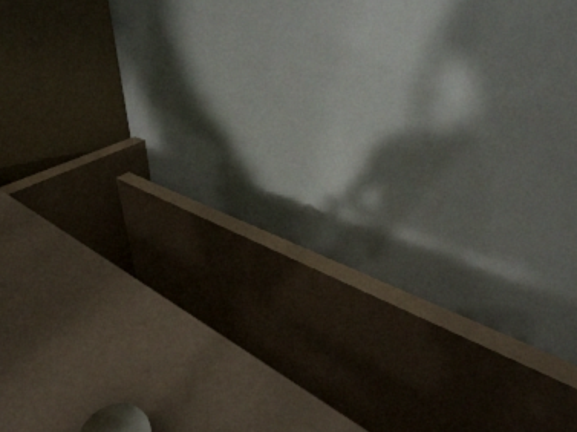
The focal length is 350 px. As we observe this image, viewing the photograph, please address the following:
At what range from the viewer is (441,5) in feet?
0.707

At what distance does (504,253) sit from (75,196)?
0.355 metres

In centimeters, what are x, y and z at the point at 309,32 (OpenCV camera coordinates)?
(0.9, -11.8, 25.0)

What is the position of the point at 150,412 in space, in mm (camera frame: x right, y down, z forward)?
(-52, 74, 116)

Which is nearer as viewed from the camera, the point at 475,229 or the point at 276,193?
the point at 475,229

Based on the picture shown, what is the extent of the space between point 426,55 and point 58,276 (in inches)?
9.45

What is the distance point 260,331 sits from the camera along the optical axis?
0.341m

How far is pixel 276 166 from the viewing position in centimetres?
30.8

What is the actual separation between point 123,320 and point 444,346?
0.204 metres

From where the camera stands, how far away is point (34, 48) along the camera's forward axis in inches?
10.47

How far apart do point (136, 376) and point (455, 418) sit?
0.785 ft

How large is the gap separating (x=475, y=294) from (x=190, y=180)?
0.271 meters

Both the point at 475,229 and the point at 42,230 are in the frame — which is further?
the point at 475,229

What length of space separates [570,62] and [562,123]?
2.8cm

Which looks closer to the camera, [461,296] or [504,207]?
[504,207]

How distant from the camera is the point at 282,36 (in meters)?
0.259

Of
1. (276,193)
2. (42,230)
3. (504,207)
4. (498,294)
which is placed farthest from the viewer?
(276,193)

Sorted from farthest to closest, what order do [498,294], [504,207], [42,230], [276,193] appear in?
[276,193], [498,294], [504,207], [42,230]

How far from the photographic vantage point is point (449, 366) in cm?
25.0

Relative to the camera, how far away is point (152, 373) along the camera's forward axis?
0.422 feet

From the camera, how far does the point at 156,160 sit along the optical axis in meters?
0.381

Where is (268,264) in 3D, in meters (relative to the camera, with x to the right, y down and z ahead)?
(-0.021, 0.043, 0.293)

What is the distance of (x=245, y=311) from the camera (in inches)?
13.36
